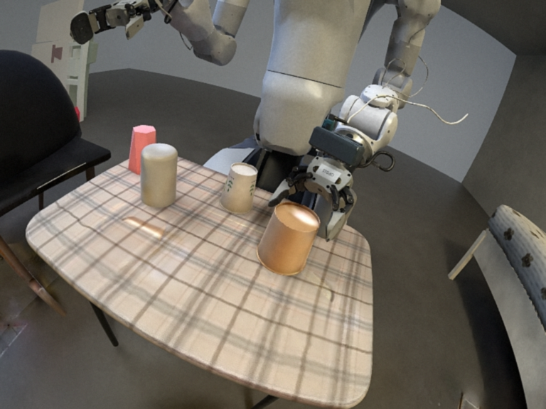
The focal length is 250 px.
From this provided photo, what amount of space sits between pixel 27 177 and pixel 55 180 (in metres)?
0.100

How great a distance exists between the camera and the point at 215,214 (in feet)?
1.552

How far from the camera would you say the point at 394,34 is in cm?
51.8

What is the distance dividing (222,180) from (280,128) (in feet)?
0.622

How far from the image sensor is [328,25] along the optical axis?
474 mm

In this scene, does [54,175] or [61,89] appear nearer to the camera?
[54,175]

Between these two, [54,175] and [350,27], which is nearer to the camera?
[350,27]

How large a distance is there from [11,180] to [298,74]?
32.48 inches

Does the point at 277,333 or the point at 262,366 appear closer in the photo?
the point at 262,366

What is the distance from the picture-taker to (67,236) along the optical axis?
31.3cm

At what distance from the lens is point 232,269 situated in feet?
1.234

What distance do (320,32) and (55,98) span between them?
2.692 ft

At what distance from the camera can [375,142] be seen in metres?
0.397

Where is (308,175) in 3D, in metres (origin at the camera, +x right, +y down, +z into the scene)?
(0.056, -0.045, 0.390)

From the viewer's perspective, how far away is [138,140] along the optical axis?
47.2 centimetres

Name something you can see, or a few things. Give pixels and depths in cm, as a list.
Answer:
- tan cup (294, 229): 35.3 cm
- paper cup (244, 184): 46.5 cm

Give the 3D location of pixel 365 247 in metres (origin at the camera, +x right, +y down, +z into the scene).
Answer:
(0.201, 0.093, 0.517)

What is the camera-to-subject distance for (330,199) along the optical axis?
389 millimetres
